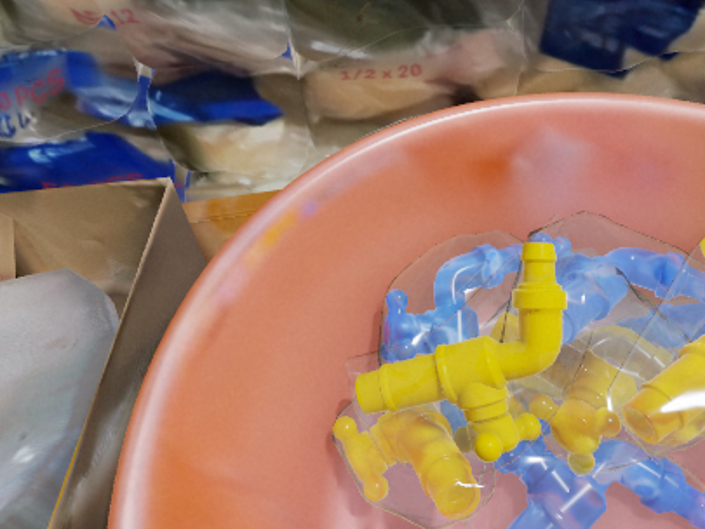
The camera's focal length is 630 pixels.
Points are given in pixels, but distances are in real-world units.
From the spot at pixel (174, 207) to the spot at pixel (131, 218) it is 3 cm.
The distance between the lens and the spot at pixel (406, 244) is 35 cm.
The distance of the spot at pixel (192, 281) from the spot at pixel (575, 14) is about 27 cm.
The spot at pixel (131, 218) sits 36 cm from the camera.
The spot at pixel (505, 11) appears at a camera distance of 35 cm.
